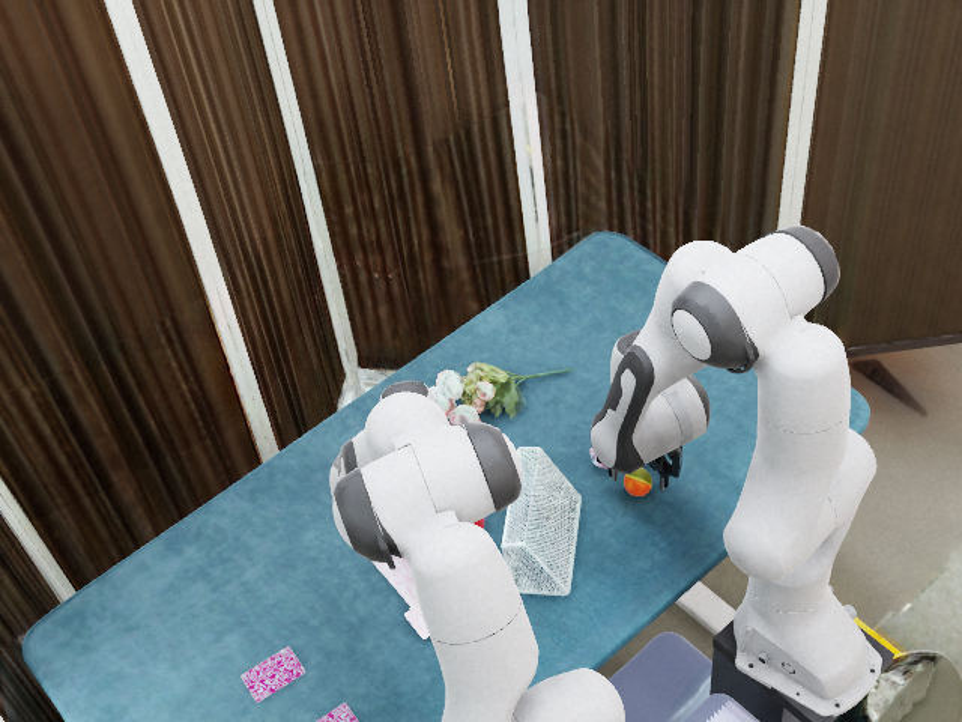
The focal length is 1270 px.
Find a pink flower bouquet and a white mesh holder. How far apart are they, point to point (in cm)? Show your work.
Pink flower bouquet: at (481, 396), depth: about 224.8 cm
White mesh holder: at (534, 459), depth: about 210.3 cm
Offset in the image plane: about 13.3 cm
Depth offset = 224.8 - 210.3 = 14.5 cm
Total distance = sqrt(offset in the image plane^2 + depth offset^2) = sqrt(13.3^2 + 14.5^2) = 19.7 cm
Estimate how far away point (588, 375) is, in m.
2.339
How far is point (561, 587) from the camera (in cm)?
201.6
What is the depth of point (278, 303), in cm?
255.3
